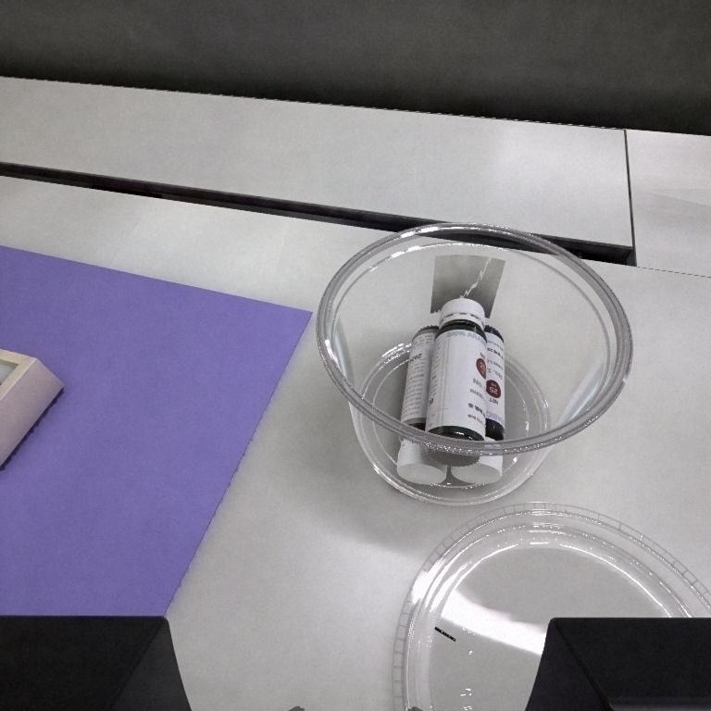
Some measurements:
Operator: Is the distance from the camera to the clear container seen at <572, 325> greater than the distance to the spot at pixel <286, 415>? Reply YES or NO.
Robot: NO.
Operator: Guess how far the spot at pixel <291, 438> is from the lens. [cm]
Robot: ~23.5 cm.
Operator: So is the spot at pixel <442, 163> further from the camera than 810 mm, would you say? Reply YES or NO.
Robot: NO.
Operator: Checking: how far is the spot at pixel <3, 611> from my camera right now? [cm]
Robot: ~19.2 cm.
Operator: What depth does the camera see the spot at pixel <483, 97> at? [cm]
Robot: ~43.6 cm.
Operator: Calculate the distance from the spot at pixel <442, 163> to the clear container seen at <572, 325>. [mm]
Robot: ~223 mm.
